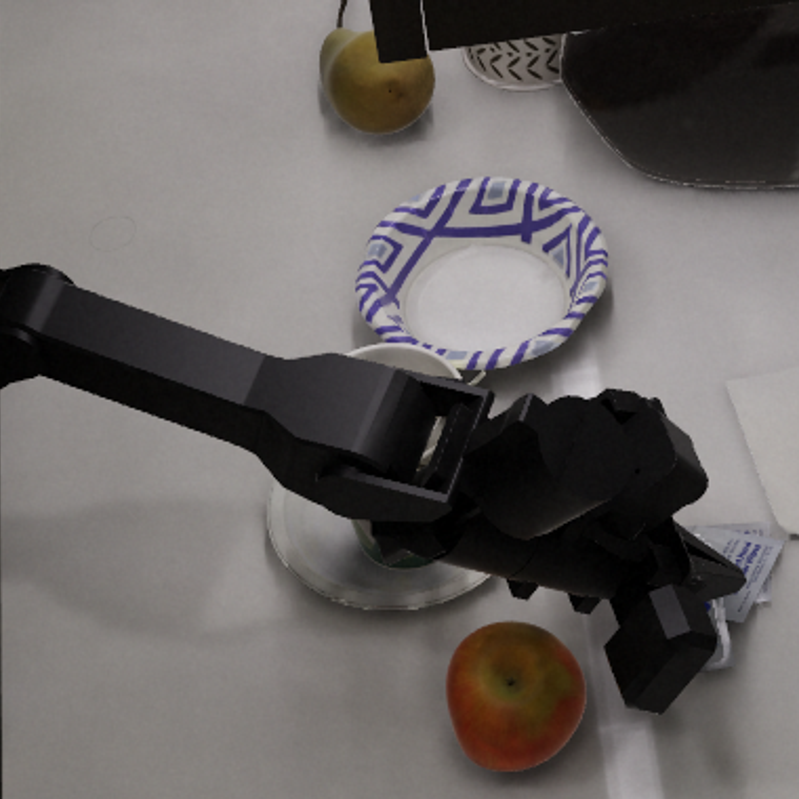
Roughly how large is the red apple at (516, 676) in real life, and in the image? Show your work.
Real size: about 8.1 cm
Edge pixels: (516, 620), (516, 771)
Size in pixels = 771 - 620 = 151 px
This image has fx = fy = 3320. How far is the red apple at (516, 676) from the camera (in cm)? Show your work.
Depth = focal length * real size / size in pixels = 3320 * 8.1 / 151 = 178.1 cm
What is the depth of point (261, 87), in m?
2.15
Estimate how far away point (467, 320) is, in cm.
200.5
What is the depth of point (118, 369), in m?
1.68
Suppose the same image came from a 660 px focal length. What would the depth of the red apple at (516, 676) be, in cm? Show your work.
Depth = focal length * real size / size in pixels = 660 * 8.1 / 151 = 35.4 cm
